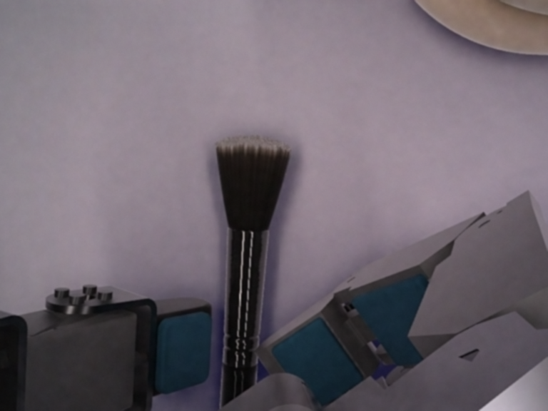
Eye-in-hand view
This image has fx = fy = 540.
What is the distance between the camera and the black makeup brush at pixel [250, 198]? (Unit: cm)
Answer:
16.8
What is the distance between the camera and the point at [485, 258]? (Unit: cm)
Answer:
9.1
What is the distance between the camera and the point at [445, 297]? (Unit: cm)
Answer:
8.5
What is the distance between the camera and the point at [266, 198]? (Unit: cm)
Answer:
16.9
